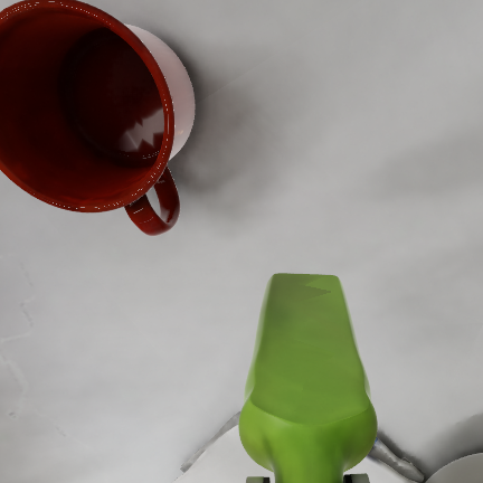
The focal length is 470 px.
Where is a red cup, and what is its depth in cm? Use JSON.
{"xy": [57, 101], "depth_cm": 27.4}
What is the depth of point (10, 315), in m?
0.344
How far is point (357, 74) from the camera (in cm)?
27.7
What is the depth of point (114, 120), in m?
0.284
